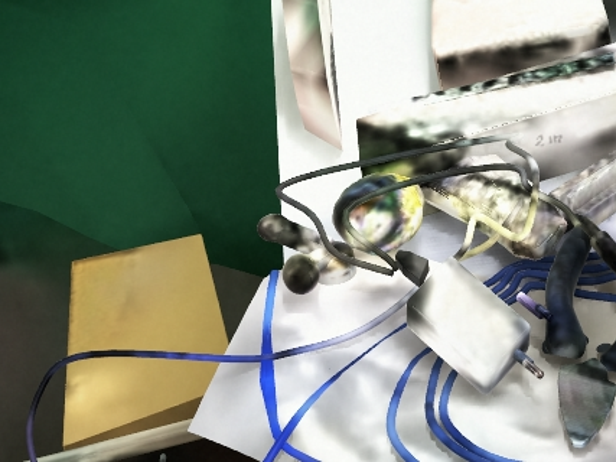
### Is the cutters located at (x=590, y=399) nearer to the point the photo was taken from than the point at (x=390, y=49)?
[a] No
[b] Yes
b

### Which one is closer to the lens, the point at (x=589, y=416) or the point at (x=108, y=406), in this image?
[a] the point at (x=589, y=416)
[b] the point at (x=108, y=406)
a

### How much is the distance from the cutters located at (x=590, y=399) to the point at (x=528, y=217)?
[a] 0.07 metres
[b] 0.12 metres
b

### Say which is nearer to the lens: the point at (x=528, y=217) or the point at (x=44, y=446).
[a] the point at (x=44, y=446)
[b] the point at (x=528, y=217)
b

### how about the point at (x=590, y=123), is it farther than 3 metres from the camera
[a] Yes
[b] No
b

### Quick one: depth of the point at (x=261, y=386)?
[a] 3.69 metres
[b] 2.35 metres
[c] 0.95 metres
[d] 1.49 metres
d

